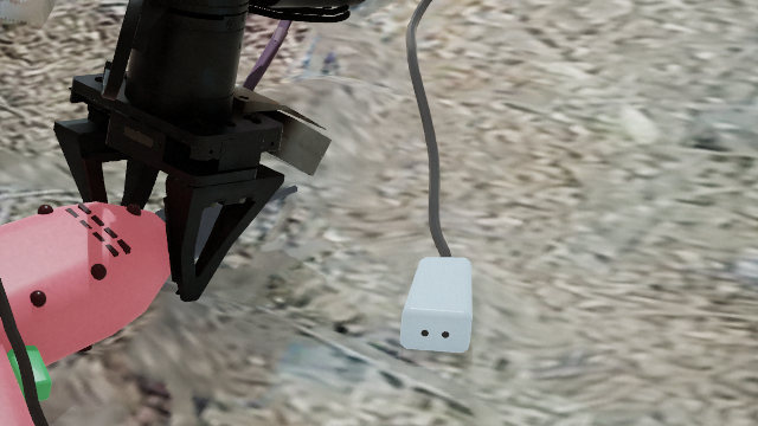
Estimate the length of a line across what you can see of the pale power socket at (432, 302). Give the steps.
True size ≈ 3.5 cm
Edges: (406, 301), (472, 306)
Size in pixels = √((472 - 406)² + (306 - 301)²) = 66 px
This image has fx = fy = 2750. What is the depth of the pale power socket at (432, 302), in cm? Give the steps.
Distance from the camera = focal length · true size / size in pixels = 2750 · 3.5 / 66 = 145.8 cm
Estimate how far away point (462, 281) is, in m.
1.479
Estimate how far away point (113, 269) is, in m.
1.402
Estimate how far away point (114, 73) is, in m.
1.387
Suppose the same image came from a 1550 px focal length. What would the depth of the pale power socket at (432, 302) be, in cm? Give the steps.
Distance from the camera = focal length · true size / size in pixels = 1550 · 3.5 / 66 = 82.2 cm
